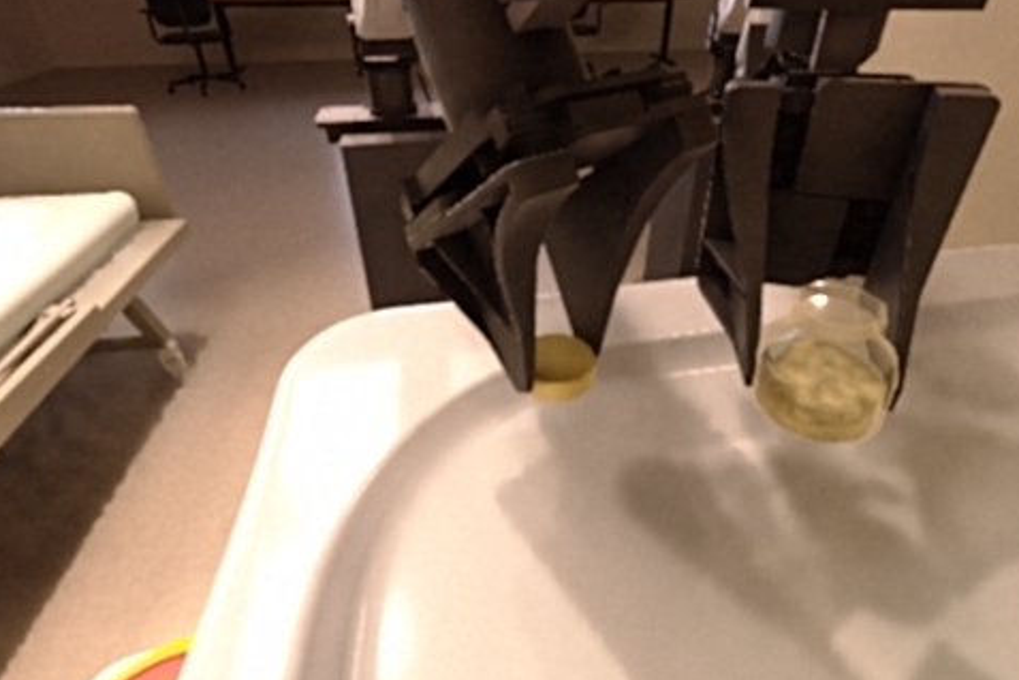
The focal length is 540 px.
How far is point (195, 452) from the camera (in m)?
1.428
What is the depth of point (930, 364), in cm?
32.2
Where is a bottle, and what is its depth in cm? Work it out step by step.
Position in the image: (825, 398)
Edge pixels: (814, 440), (841, 284)
Apparent span = √((841 − 814)² + (440 − 284)²) = 158 px
Actual span ≈ 5.9 cm
Depth = focal length × actual span ÷ apparent span = 540 × 5.9 ÷ 158 = 20.2 cm
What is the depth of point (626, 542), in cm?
22.5
